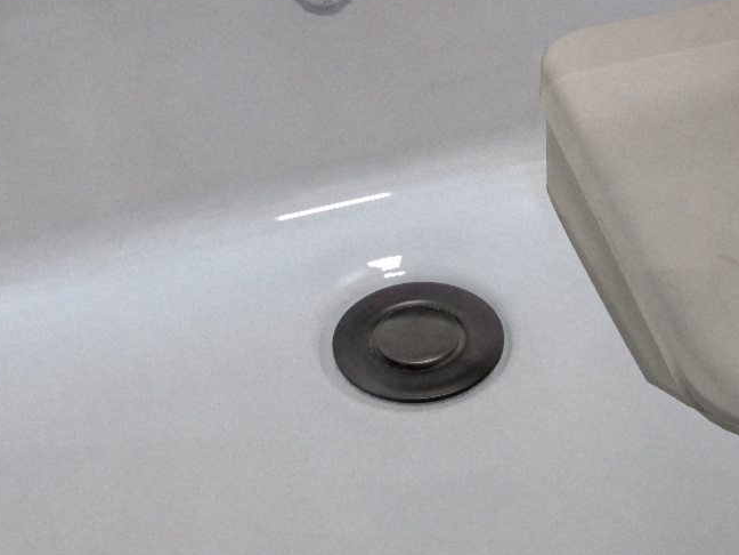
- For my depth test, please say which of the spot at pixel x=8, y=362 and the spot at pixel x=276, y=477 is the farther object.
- the spot at pixel x=8, y=362
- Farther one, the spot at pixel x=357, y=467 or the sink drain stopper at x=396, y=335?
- the sink drain stopper at x=396, y=335
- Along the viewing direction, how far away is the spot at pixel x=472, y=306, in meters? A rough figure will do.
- 0.26 m
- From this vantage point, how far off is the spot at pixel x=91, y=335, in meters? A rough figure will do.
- 0.26 m
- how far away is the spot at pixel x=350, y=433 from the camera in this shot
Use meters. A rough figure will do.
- 0.21 m
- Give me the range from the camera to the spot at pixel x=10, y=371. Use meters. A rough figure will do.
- 0.24 m
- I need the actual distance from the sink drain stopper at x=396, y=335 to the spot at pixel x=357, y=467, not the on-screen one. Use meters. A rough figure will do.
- 0.06 m
